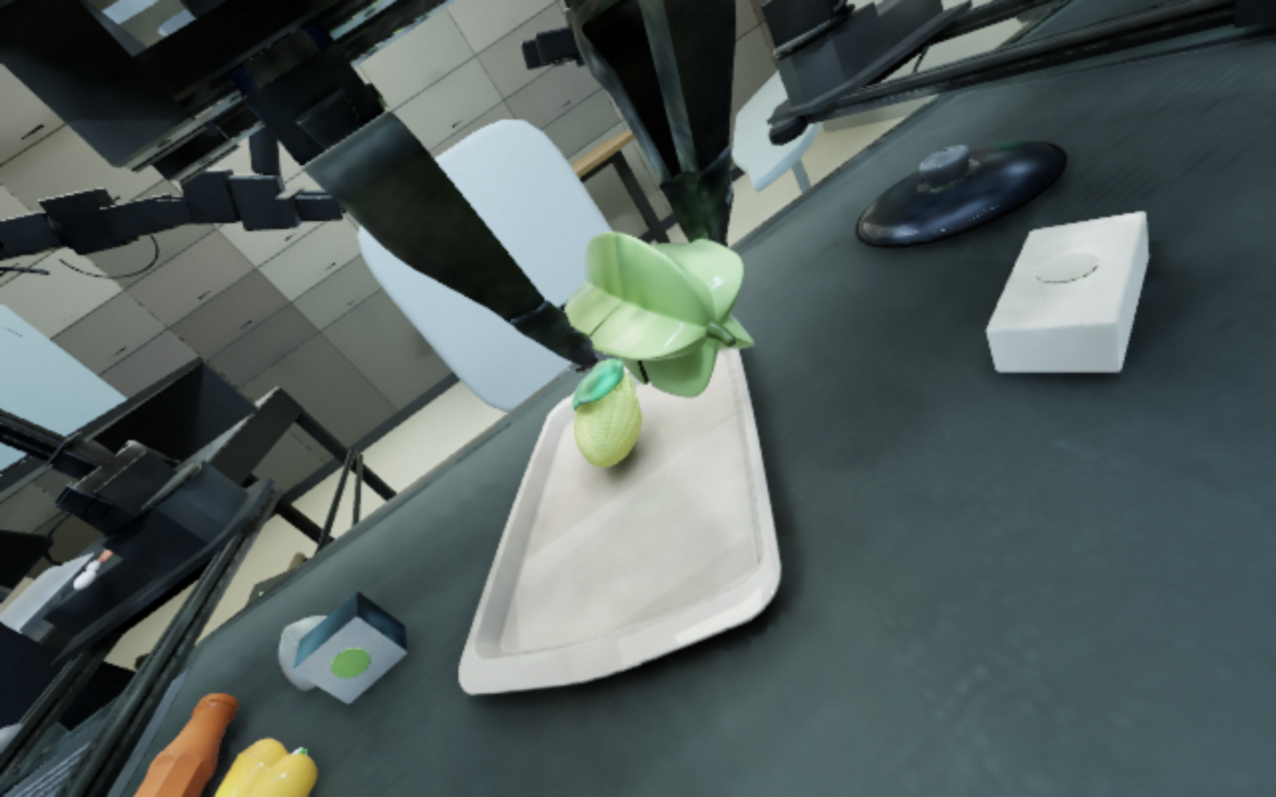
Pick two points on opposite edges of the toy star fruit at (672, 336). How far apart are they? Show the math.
Actual span ~ 4.7 cm
Endpoints: (660, 390), (696, 239)
Span in pixels = sqrt((696 - 660)**2 + (390 - 239)**2) = 155 px
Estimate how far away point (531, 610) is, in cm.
24.1
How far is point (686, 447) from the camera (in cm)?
27.4
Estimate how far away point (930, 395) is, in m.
0.22
